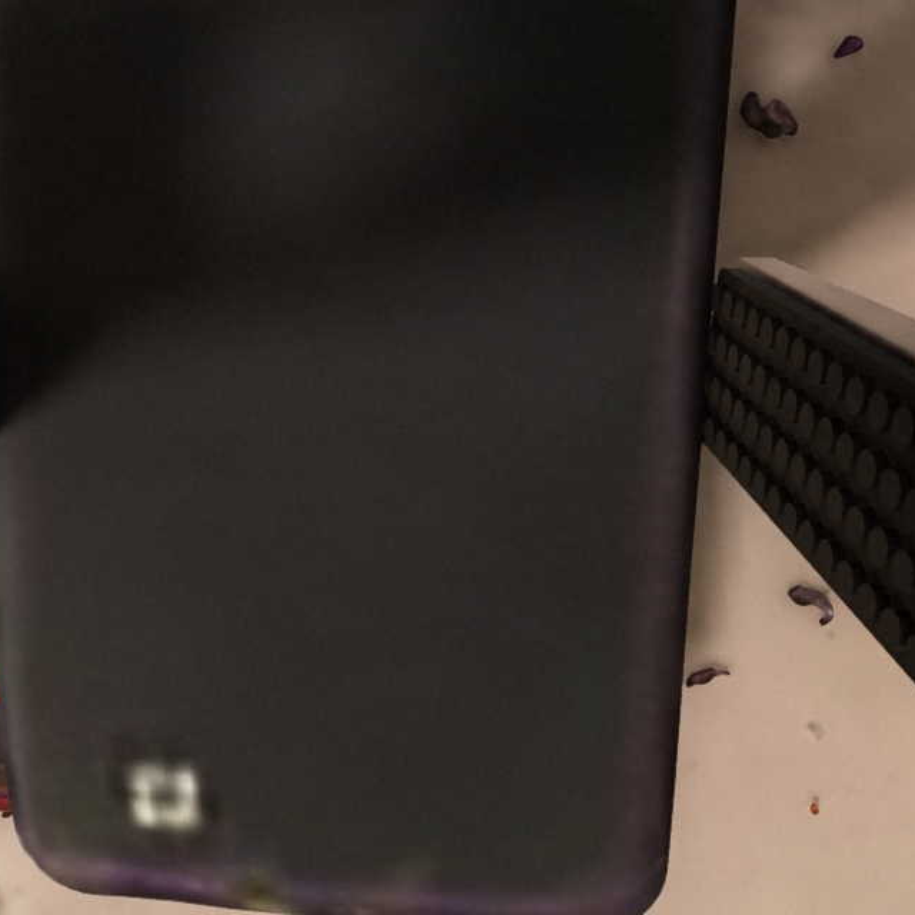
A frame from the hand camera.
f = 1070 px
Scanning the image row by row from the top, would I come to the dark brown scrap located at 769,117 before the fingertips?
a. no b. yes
b.
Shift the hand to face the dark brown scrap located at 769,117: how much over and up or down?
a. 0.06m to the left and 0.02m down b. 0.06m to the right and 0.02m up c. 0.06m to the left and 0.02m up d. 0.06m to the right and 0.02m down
b.
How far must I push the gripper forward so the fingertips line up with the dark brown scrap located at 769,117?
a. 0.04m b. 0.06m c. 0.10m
a.
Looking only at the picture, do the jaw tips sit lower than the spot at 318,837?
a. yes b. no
b.
